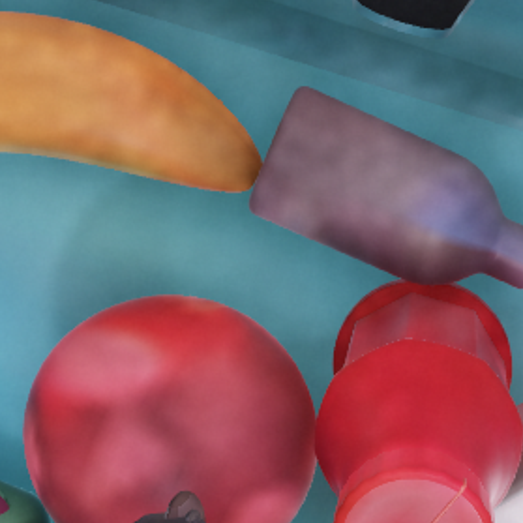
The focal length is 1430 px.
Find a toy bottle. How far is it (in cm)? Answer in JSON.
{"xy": [351, 158], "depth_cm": 21.3}
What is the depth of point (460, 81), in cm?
22.8
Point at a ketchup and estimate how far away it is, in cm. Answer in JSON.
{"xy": [418, 477], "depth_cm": 17.1}
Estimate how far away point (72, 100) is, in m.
0.210
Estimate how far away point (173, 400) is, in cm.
20.4
